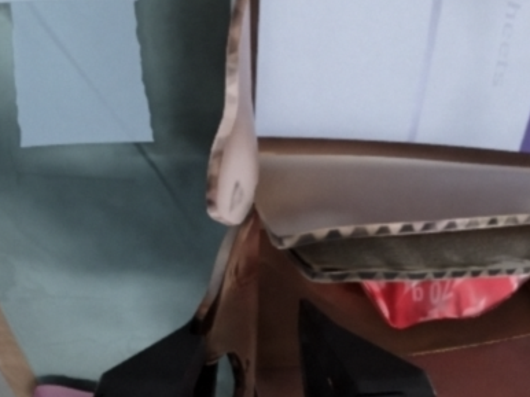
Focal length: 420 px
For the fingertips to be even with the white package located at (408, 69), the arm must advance 2.0 cm.
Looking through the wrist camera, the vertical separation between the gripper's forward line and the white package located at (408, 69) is 9.2 cm up.
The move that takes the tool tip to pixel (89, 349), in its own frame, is 17.0 cm left, 19.1 cm down and 17.4 cm forward.
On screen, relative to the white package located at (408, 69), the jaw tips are lower.
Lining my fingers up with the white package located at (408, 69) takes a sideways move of 5.5 cm right.
